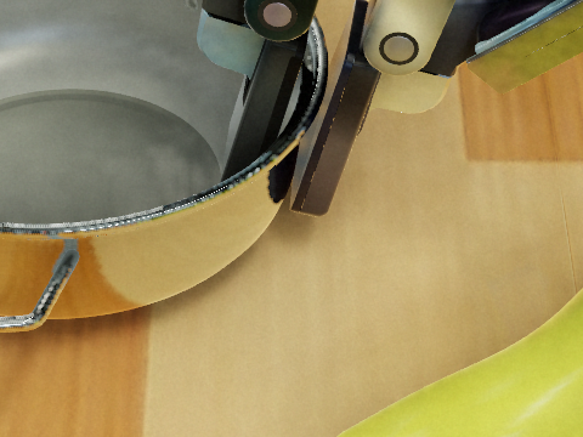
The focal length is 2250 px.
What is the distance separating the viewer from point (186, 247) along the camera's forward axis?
0.389m

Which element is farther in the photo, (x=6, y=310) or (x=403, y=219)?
(x=403, y=219)

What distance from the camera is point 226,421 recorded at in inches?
15.17

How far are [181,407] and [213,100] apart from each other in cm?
8.2

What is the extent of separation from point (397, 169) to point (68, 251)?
8.6 centimetres

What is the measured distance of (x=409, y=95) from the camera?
1.302ft

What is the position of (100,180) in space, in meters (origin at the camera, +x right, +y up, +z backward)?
(-0.036, 0.007, -0.429)

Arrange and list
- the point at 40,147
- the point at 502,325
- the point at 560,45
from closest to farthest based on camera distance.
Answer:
the point at 560,45 < the point at 502,325 < the point at 40,147

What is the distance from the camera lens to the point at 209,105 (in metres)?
0.447

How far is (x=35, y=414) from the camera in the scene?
0.386 meters

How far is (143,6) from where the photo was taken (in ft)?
1.486

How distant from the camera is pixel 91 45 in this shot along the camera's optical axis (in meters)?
0.457

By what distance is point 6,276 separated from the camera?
0.384 metres

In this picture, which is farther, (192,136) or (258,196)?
(192,136)

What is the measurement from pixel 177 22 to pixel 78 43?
22mm

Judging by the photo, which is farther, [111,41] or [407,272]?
[111,41]

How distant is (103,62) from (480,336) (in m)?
0.104

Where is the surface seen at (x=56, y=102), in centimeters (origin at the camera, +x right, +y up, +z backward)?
(-4.7, 2.3, -44.7)

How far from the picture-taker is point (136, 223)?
37.4cm

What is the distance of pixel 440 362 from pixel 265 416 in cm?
3.4

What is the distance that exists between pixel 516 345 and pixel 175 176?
3.85 inches

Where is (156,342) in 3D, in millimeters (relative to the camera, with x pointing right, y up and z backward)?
(-24, -22, -400)

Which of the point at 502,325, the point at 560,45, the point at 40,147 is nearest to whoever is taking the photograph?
the point at 560,45
